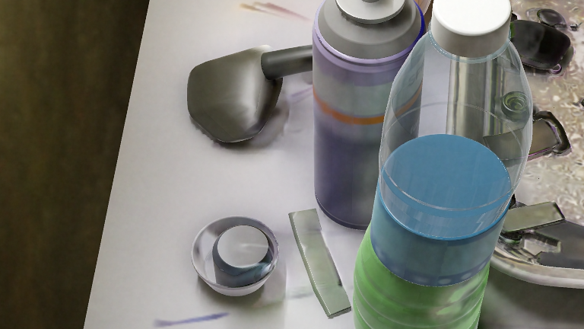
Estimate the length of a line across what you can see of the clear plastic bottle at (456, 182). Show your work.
Real span ≈ 5.6 cm
Edge pixels: (378, 167), (513, 194)
Span in the image = √((513 - 378)² + (194 - 167)²) = 138 px
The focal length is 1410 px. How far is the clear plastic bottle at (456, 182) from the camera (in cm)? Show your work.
Distance = focal length × real span / span in the image = 1410 × 5.6 / 138 = 57.2 cm
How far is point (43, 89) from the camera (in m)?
0.968
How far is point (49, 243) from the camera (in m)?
1.010
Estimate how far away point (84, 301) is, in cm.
113.9
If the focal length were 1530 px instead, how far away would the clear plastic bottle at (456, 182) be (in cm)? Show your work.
Distance = focal length × real span / span in the image = 1530 × 5.6 / 138 = 62.1 cm
